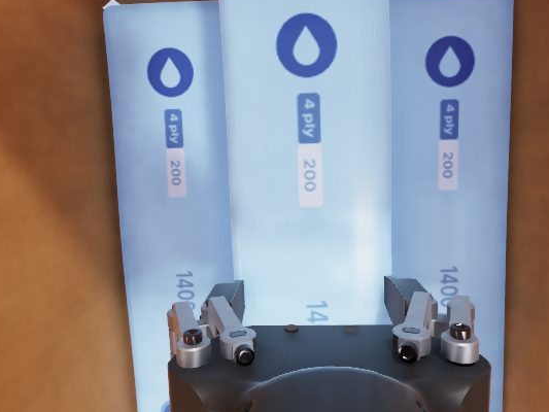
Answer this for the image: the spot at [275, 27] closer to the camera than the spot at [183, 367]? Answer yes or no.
no

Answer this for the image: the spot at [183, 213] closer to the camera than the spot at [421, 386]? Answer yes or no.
no

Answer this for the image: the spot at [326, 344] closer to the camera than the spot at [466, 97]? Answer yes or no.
yes

